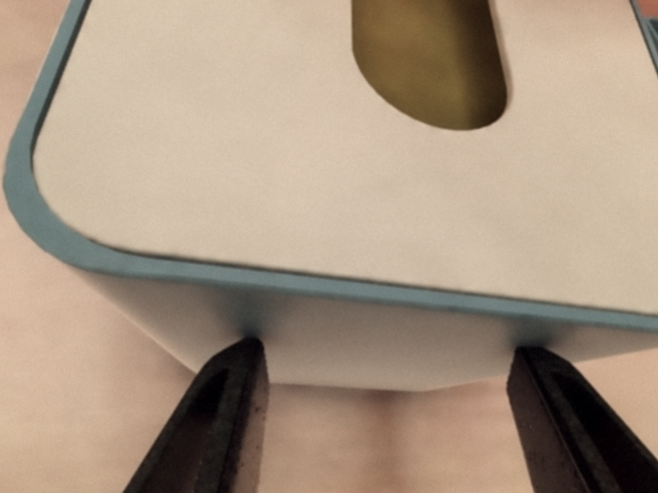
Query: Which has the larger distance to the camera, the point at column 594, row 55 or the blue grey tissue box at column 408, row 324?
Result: the point at column 594, row 55
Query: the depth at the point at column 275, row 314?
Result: 67mm
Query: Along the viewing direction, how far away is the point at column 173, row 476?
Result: 62mm
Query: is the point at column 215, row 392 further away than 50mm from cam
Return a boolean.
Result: true
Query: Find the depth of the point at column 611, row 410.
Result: 65mm
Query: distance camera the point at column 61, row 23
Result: 68mm
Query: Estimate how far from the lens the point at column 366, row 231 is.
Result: 64mm
